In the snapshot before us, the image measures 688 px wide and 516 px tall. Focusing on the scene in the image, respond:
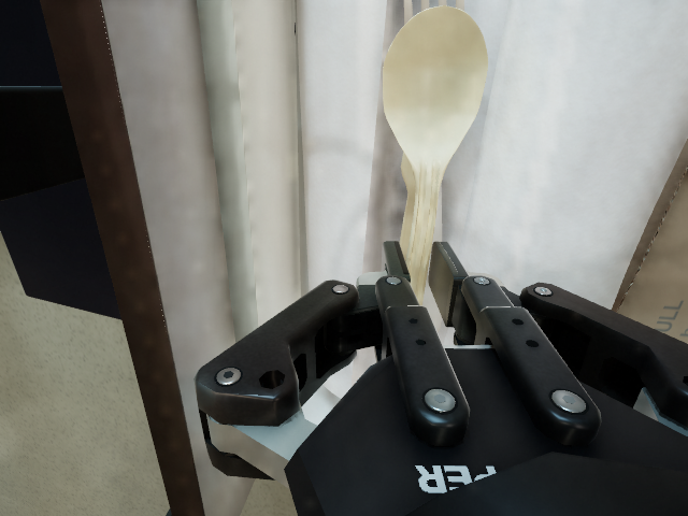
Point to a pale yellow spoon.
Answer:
(441, 53)

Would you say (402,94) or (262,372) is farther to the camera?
(402,94)

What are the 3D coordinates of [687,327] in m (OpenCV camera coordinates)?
(0.206, 0.042, 0.229)

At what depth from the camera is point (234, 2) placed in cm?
13.4

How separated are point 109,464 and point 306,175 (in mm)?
1568

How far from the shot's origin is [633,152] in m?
0.147

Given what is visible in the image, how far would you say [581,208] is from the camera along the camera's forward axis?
0.512 feet

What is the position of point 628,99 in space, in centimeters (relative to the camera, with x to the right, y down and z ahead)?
(10.3, -5.8, 13.9)

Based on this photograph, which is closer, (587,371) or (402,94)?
(587,371)

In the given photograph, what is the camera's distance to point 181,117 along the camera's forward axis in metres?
0.133

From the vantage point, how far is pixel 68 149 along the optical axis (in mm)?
341

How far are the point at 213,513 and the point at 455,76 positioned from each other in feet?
0.739

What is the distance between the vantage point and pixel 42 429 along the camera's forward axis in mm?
1309

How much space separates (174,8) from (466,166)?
0.448ft

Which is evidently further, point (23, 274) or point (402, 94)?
point (23, 274)

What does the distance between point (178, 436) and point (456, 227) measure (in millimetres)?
162

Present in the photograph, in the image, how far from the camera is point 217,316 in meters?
0.173

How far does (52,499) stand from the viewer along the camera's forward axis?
1.487 m
